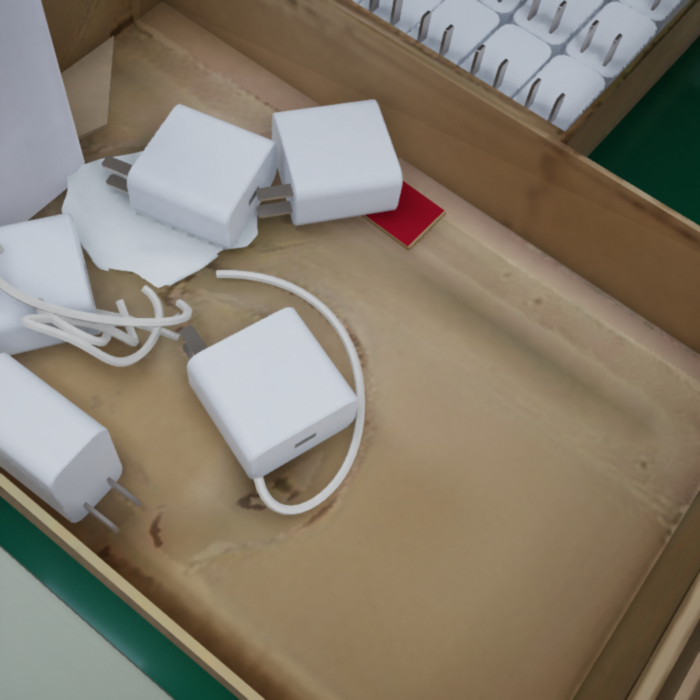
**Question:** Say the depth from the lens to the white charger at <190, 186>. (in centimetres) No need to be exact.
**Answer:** 38cm.

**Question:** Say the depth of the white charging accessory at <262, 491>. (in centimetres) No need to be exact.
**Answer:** 34cm.

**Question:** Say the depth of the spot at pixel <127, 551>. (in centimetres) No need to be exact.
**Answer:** 34cm.

